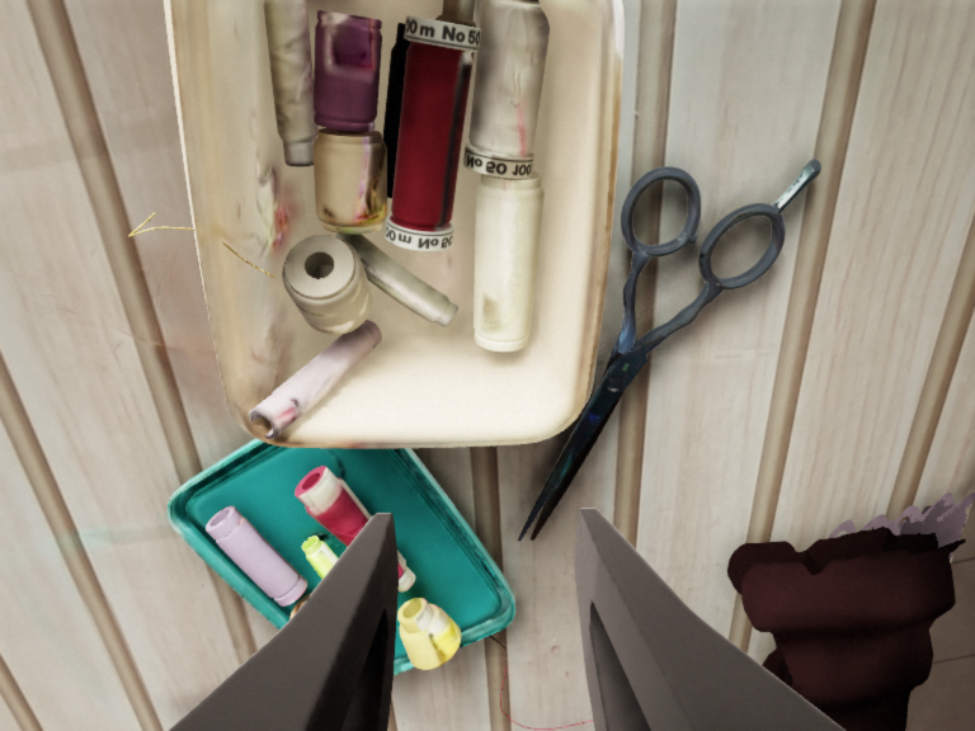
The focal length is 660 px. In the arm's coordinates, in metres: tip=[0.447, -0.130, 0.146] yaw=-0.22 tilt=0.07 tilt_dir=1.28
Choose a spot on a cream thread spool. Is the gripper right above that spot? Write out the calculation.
Cream thread spool: pixel (513, 268)
Where the gripper would land: (476, 300)
Gap right in the picture ~ 0.012 m
Gap up in the picture ~ 0.012 m
Picture right, in the arm's axes = (cos(yaw), sin(yaw)) = (cos(-0.22), sin(-0.22)) = (0.976, -0.218)
Picture up, in the arm's axes = (-sin(yaw), cos(yaw)) = (0.218, 0.976)
Move = gap right * picture right + gap up * picture up = 0.012 * (0.976, -0.218) + 0.012 * (0.218, 0.976) = (0.014, 0.009) m
New position = tip + move = (0.447, -0.130) + (0.014, 0.009) = (0.461, -0.121) m
Distance to move = sqrt(0.014**2 + 0.009**2) = 0.017 m
Lined up (within 0.02 m)? 0.017 < 0.02, so yes
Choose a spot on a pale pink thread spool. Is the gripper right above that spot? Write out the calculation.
Pale pink thread spool: pixel (312, 378)
Where the gripper would land: (476, 300)
Gap right in the picture ~ -0.048 m
Gap up in the picture ~ -0.015 m
Picture right, in the arm's axes = (cos(yaw), sin(yaw)) = (cos(-0.22), sin(-0.22)) = (0.976, -0.218)
Picture up, in the arm's axes = (-sin(yaw), cos(yaw)) = (0.218, 0.976)
Move = gap right * picture right + gap up * picture up = -0.048 * (0.976, -0.218) + (-0.015) * (0.218, 0.976) = (-0.050, -0.004) m
New position = tip + move = (0.447, -0.130) + (-0.050, -0.004) = (0.397, -0.134) m
Distance to move = sqrt((-0.050)**2 + (-0.004)**2) = 0.050 m
Lined up (within 0.02 m)? 0.050 >= 0.02, so no
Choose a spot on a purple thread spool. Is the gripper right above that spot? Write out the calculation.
Purple thread spool: pixel (337, 79)
Where the gripper would land: (476, 300)
Gap right in the picture ~ -0.035 m
Gap up in the picture ~ 0.065 m
Picture right, in the arm's axes = (cos(yaw), sin(yaw)) = (cos(-0.22), sin(-0.22)) = (0.976, -0.218)
Picture up, in the arm's axes = (-sin(yaw), cos(yaw)) = (0.218, 0.976)
Move = gap right * picture right + gap up * picture up = -0.035 * (0.976, -0.218) + 0.065 * (0.218, 0.976) = (-0.020, 0.071) m
New position = tip + move = (0.447, -0.130) + (-0.020, 0.071) = (0.427, -0.059) m
Distance to move = sqrt((-0.020)**2 + 0.071**2) = 0.074 m
Lined up (within 0.02 m)? 0.074 >= 0.02, so no
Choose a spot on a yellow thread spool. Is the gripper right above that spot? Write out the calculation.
Yellow thread spool: pixel (418, 618)
Where the gripper would land: (476, 300)
Gap right in the picture ~ -0.025 m
Gap up in the picture ~ -0.127 m
Picture right, in the arm's axes = (cos(yaw), sin(yaw)) = (cos(-0.22), sin(-0.22)) = (0.976, -0.218)
Picture up, in the arm's axes = (-sin(yaw), cos(yaw)) = (0.218, 0.976)
Move = gap right * picture right + gap up * picture up = -0.025 * (0.976, -0.218) + (-0.127) * (0.218, 0.976) = (-0.052, -0.119) m
New position = tip + move = (0.447, -0.130) + (-0.052, -0.119) = (0.395, -0.249) m
Distance to move = sqrt((-0.052)**2 + (-0.119)**2) = 0.130 m
Lined up (within 0.02 m)? 0.130 >= 0.02, so no
